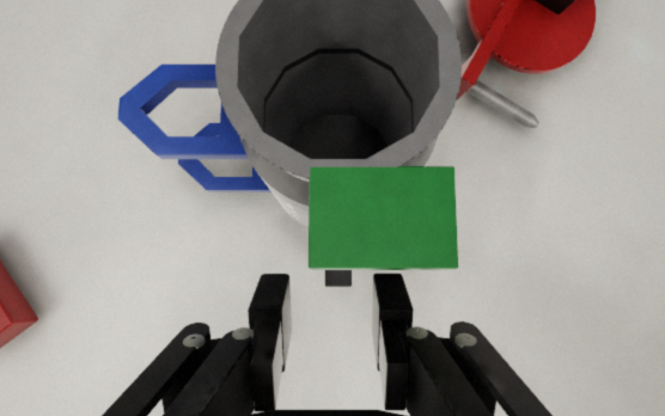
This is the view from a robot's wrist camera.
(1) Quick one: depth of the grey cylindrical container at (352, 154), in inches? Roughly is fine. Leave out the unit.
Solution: 7
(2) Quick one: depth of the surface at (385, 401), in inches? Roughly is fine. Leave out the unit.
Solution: 4
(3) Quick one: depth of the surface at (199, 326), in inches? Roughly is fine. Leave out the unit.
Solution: 4
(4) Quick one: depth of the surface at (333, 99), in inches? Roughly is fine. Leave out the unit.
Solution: 7
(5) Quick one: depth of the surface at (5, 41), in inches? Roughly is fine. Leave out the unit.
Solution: 8
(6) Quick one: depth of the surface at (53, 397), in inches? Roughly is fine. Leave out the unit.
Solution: 7
